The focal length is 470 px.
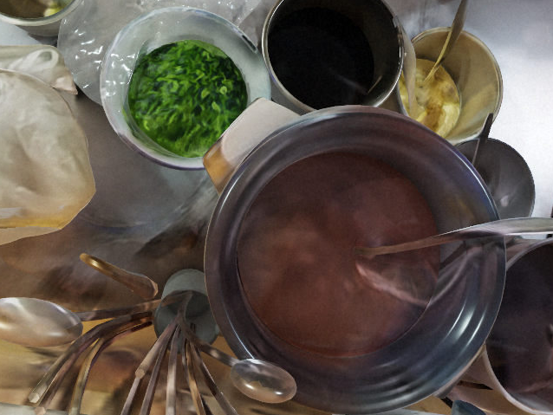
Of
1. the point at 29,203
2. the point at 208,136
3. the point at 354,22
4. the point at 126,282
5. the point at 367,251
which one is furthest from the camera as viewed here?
the point at 354,22

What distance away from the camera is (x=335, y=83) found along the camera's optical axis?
56.6 centimetres

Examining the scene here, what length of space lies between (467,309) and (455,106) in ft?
0.97

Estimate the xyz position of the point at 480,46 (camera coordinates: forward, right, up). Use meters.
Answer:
(0.553, 0.239, 0.189)

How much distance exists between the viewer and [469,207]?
1.406 feet

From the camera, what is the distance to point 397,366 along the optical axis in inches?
17.10

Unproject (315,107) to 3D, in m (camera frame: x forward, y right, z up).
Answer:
(0.561, 0.046, 0.120)

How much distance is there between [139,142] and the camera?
1.633 feet

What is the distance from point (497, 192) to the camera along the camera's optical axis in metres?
0.63

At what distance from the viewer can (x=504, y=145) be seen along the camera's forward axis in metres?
0.56

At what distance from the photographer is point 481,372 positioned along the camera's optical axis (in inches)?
21.72

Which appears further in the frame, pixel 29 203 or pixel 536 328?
pixel 536 328

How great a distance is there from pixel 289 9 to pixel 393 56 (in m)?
0.13

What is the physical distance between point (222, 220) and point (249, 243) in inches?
2.87

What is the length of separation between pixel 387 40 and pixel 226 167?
26.4 centimetres

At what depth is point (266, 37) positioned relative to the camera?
48.5cm

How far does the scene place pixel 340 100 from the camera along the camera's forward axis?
0.57 metres

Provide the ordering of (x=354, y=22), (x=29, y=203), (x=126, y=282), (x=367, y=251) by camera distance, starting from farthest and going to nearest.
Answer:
(x=354, y=22)
(x=367, y=251)
(x=29, y=203)
(x=126, y=282)

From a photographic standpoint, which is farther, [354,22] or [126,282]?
[354,22]

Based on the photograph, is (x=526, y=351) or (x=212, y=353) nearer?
(x=212, y=353)

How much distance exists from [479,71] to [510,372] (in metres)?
0.37

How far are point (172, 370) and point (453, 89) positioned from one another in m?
0.50

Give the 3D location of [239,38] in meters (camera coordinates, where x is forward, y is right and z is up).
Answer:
(0.503, -0.040, 0.184)
